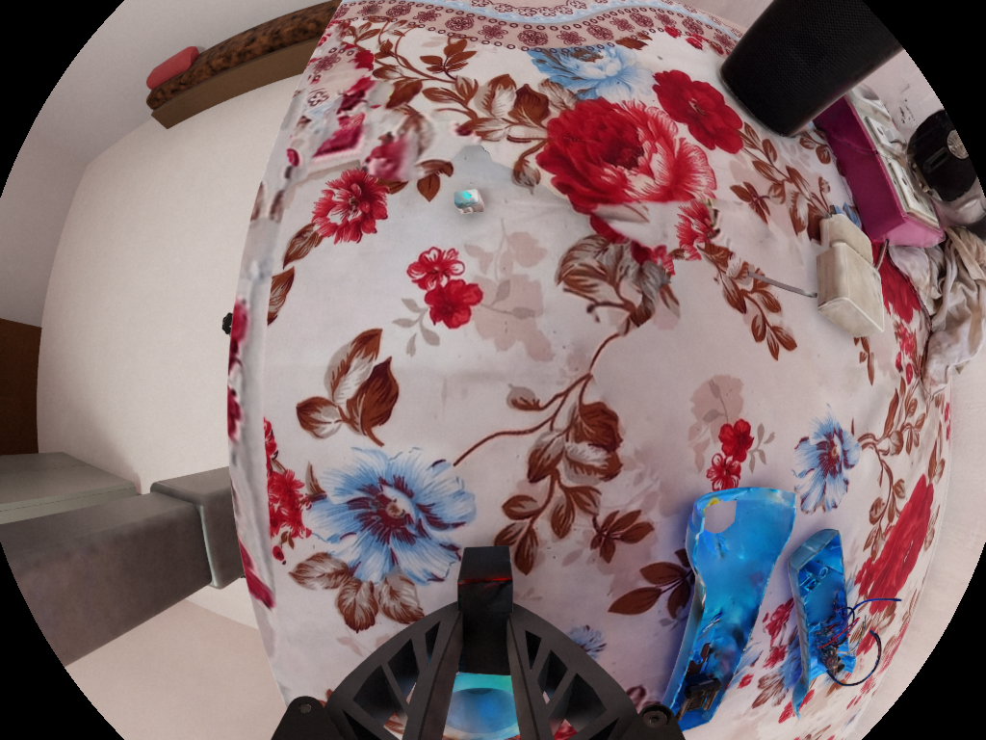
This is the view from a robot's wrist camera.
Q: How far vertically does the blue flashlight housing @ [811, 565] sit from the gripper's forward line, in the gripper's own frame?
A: down by 1.1 inches
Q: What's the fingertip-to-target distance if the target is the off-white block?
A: 9.7 inches
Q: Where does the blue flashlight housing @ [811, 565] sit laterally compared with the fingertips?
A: right by 7.4 inches
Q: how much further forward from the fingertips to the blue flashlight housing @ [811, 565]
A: 0.9 inches
